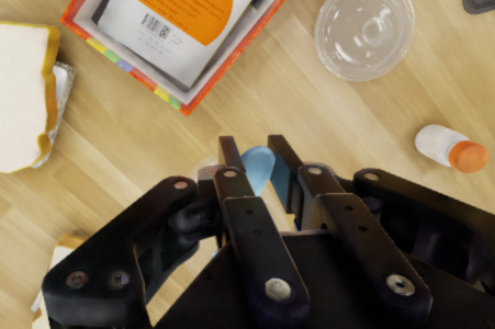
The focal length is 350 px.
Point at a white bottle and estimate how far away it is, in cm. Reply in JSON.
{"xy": [434, 138], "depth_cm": 33.3}
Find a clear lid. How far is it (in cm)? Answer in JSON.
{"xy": [347, 31], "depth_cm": 30.7}
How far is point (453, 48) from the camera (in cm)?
33.5
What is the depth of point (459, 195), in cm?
38.1
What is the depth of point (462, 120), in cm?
35.6
